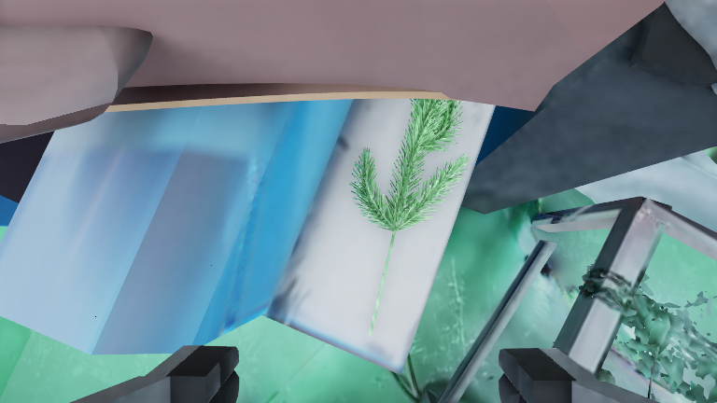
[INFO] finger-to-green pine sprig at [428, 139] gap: 8.3 in.
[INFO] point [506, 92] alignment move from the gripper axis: 2.0 in to the right, then 3.5 in up.
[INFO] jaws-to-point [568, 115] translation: 7.8 in to the right, then 5.2 in up, then 8.4 in forward.
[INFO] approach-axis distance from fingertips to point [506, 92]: 0.9 in.
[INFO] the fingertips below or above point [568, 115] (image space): Below.
